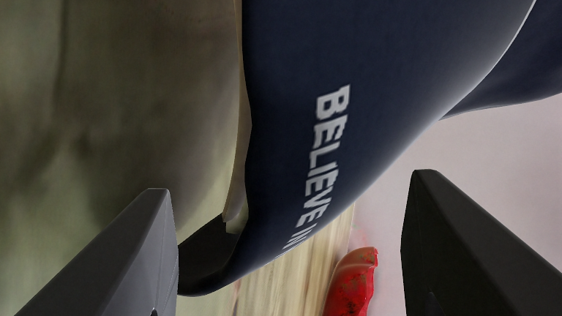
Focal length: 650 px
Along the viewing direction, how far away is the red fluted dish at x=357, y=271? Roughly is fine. 61 cm
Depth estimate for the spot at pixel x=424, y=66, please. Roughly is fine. 10 cm
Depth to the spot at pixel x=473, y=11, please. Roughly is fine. 11 cm
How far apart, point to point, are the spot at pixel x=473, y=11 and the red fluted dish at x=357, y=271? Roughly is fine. 52 cm
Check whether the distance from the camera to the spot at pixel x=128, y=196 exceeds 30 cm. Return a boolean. false
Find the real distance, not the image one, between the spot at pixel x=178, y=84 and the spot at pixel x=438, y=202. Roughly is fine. 11 cm
